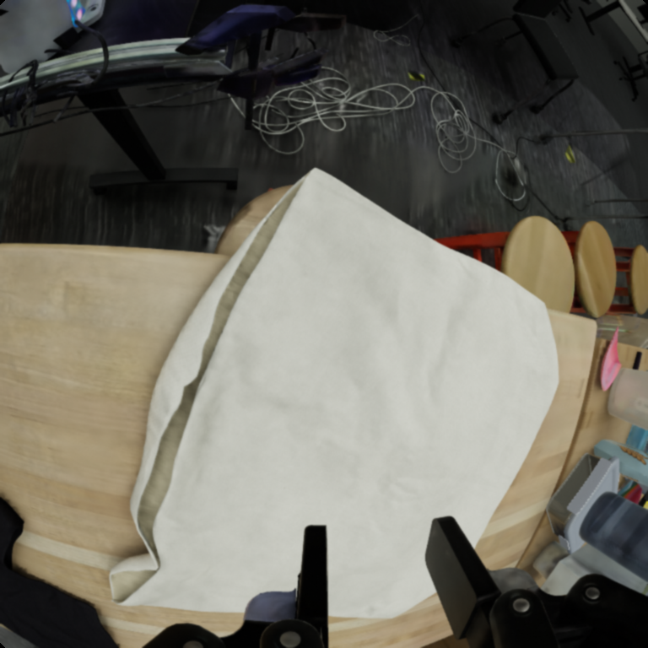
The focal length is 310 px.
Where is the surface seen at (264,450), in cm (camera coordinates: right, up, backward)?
(-4.1, -8.6, -20.0)

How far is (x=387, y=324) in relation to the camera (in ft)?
0.69

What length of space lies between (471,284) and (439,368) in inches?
2.72

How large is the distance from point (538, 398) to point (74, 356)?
410 millimetres

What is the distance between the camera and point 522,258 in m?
0.64

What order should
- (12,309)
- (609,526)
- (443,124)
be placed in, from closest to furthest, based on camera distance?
(12,309)
(609,526)
(443,124)

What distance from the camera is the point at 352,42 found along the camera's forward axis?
109.0 cm

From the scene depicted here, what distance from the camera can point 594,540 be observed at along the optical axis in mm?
252

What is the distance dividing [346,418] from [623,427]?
0.63 meters

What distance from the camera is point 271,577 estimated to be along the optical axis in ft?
0.69

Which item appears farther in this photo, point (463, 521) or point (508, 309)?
point (463, 521)

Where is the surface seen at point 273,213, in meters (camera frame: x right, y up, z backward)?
(-0.031, 0.068, -0.183)

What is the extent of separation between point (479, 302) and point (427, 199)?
1.22 meters

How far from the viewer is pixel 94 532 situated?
0.17 m

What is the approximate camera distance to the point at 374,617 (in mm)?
245

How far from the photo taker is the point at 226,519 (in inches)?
7.72

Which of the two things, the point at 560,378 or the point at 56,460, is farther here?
the point at 560,378
